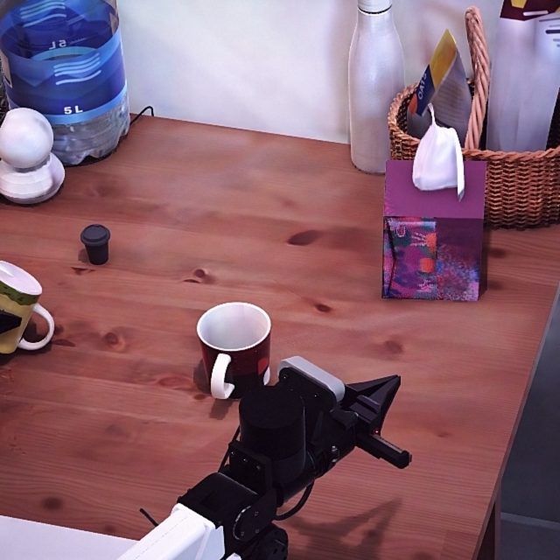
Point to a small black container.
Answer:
(96, 251)

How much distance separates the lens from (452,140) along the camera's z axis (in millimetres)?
2492

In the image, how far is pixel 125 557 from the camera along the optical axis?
1983mm

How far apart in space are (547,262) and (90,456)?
0.602 metres

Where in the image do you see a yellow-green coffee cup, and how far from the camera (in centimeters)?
(16, 280), 249.7 centimeters

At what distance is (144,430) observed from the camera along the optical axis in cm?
242.2

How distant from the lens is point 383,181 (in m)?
2.746

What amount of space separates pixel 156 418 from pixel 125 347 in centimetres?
12.8

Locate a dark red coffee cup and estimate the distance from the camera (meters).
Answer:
(229, 372), 2.419 meters

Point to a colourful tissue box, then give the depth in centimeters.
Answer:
(420, 233), 250.2 centimeters

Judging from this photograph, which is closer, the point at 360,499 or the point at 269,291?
the point at 360,499

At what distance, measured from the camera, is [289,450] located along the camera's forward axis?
6.723ft

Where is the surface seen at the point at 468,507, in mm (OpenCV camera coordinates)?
(198, 238, 2304)

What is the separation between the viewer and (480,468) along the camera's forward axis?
7.699 ft

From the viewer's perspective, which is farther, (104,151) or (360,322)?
(104,151)

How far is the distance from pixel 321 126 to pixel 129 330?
0.440 metres

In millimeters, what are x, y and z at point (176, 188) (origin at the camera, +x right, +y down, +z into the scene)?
(-130, -115, 2759)

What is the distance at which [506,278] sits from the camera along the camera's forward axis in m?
2.587

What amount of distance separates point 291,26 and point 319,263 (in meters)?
0.320

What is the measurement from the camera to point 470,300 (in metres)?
2.559

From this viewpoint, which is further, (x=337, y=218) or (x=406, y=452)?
(x=337, y=218)
